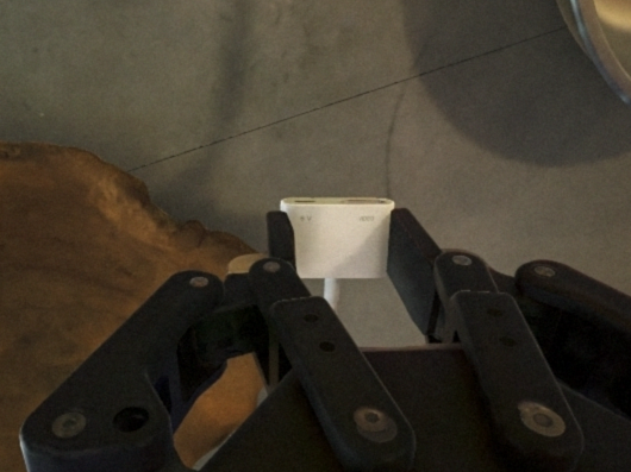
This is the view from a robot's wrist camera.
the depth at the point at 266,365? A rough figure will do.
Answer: 5 in
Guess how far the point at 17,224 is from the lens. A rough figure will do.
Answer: 9 in
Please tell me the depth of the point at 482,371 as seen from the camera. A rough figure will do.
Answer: 3 in
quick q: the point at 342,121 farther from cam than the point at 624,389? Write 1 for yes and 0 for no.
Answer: 1
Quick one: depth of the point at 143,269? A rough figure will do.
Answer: 10 in
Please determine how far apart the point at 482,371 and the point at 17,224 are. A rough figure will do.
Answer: 8 in
